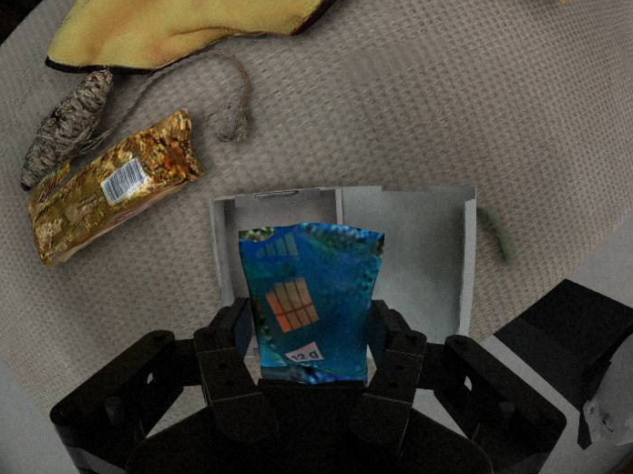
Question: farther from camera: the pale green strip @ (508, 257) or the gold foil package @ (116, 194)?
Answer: The pale green strip.

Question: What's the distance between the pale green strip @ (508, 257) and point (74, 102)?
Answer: Around 0.414 m.

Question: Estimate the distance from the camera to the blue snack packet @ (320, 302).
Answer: Around 0.134 m.

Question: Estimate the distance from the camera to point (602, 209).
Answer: Around 0.273 m.

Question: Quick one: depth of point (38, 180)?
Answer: Around 0.215 m.

